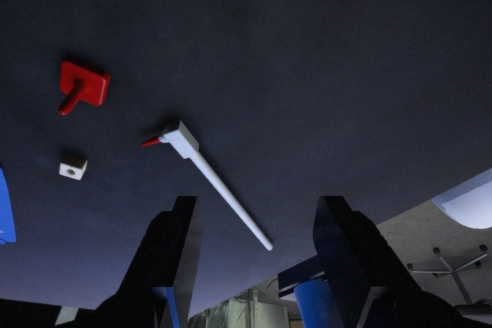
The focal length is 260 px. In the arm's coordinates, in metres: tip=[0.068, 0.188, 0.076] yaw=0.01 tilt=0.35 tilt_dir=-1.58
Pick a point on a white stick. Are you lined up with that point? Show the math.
White stick: pixel (177, 127)
Spot straight below the gripper: (251, 68)
Offset right in the picture ≈ -0.051 m
Offset up in the picture ≈ -0.039 m
Picture right, in the arm's axes = (cos(yaw), sin(yaw)) = (cos(0.01), sin(0.01)) = (1.000, 0.010)
Picture up, in the arm's axes = (-sin(yaw), cos(yaw)) = (-0.010, 1.000)
Move = offset right * picture right + offset up * picture up = -0.051 * (1.000, 0.010) + (-0.039) * (-0.010, 1.000) = (-0.051, -0.040) m
Target = tip + move = (0.068, 0.188) + (-0.051, -0.040) = (0.017, 0.148) m
Distance to move = sqrt((-0.051)^2 + (-0.040)^2) = 0.065 m
Lined up (within 0.02 m)? 0.065 >= 0.02, so no
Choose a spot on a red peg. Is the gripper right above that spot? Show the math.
Red peg: pixel (74, 81)
Spot straight below the gripper: (251, 68)
Offset right in the picture ≈ -0.108 m
Offset up in the picture ≈ -0.004 m
Picture right, in the arm's axes = (cos(yaw), sin(yaw)) = (cos(0.01), sin(0.01)) = (1.000, 0.010)
Picture up, in the arm's axes = (-sin(yaw), cos(yaw)) = (-0.010, 1.000)
Move = offset right * picture right + offset up * picture up = -0.108 * (1.000, 0.010) + (-0.004) * (-0.010, 1.000) = (-0.108, -0.005) m
Target = tip + move = (0.068, 0.188) + (-0.108, -0.005) = (-0.040, 0.183) m
Distance to move = sqrt((-0.108)^2 + (-0.005)^2) = 0.108 m
Lined up (within 0.02 m)? 0.108 >= 0.02, so no
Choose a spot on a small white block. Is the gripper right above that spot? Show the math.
Small white block: pixel (71, 162)
Spot straight below the gripper: (251, 68)
Offset right in the picture ≈ -0.146 m
Offset up in the picture ≈ -0.079 m
Picture right, in the arm's axes = (cos(yaw), sin(yaw)) = (cos(0.01), sin(0.01)) = (1.000, 0.010)
Picture up, in the arm's axes = (-sin(yaw), cos(yaw)) = (-0.010, 1.000)
Move = offset right * picture right + offset up * picture up = -0.146 * (1.000, 0.010) + (-0.079) * (-0.010, 1.000) = (-0.145, -0.080) m
Target = tip + move = (0.068, 0.188) + (-0.145, -0.080) = (-0.077, 0.108) m
Distance to move = sqrt((-0.145)^2 + (-0.080)^2) = 0.166 m
Lined up (within 0.02 m)? 0.166 >= 0.02, so no
